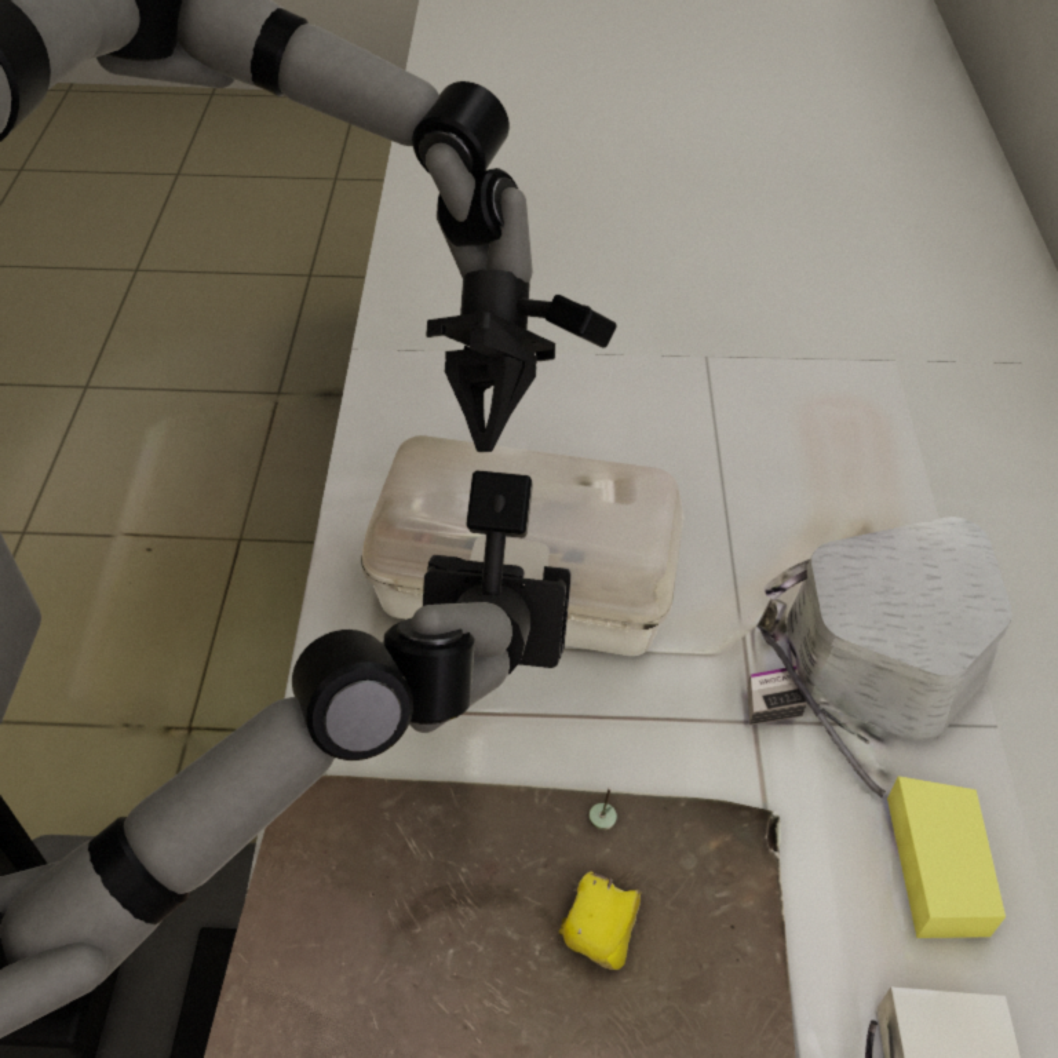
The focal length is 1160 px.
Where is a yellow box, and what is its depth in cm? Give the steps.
Position in the image: (956, 901)
Endpoints: (929, 781), (963, 937)
Apparent size = sqrt((963 - 929)**2 + (937 - 781)**2) = 160 px
True size ~ 12.2 cm
Depth = focal length * true size / apparent size = 1160 * 12.2 / 160 = 88.5 cm
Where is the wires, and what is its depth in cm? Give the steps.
Position in the image: (796, 682)
Endpoints: (760, 630), (881, 797)
Apparent size = sqrt((881 - 760)**2 + (797 - 630)**2) = 206 px
True size ~ 18.7 cm
Depth = focal length * true size / apparent size = 1160 * 18.7 / 206 = 105.3 cm
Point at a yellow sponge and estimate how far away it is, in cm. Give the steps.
Position in the image: (605, 944)
Endpoints: (588, 955), (614, 886)
Apparent size = sqrt((614 - 588)**2 + (955 - 886)**2) = 74 px
True size ~ 5.7 cm
Depth = focal length * true size / apparent size = 1160 * 5.7 / 74 = 89.4 cm
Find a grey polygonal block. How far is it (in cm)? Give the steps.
Position in the image: (925, 584)
Endpoints: (858, 719), (937, 519)
Apparent size = sqrt((937 - 858)**2 + (719 - 519)**2) = 215 px
True size ~ 19.8 cm
Depth = focal length * true size / apparent size = 1160 * 19.8 / 215 = 106.8 cm
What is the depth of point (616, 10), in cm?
195.5
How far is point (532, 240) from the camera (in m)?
1.518
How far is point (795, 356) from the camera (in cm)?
136.8
